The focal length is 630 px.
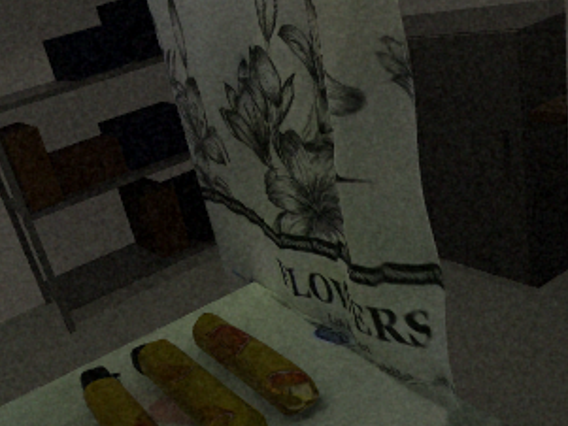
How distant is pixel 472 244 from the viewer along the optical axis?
2236 millimetres

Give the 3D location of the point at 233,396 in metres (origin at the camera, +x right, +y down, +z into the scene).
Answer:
(-0.052, 0.187, 0.624)

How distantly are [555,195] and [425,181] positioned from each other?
43.4 cm

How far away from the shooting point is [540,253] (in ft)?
6.833

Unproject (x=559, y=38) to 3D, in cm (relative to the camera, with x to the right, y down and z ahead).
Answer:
(78.7, -49.7, 191.8)

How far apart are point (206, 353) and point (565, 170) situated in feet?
5.401

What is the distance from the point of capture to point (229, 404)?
613mm

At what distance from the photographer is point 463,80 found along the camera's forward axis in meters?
2.017

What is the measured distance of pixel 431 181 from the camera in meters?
2.292

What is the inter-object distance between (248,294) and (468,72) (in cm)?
134.6

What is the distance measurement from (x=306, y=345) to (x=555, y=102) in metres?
1.045

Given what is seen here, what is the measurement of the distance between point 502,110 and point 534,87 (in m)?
0.102

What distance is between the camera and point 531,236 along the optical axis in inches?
80.36

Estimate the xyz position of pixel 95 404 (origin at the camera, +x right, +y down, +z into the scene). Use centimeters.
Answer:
(-20.7, 21.0, 66.1)

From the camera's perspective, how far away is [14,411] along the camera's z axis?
0.752 m

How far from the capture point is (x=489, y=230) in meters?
2.150

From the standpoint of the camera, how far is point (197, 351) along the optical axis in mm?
800

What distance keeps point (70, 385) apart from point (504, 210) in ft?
5.346
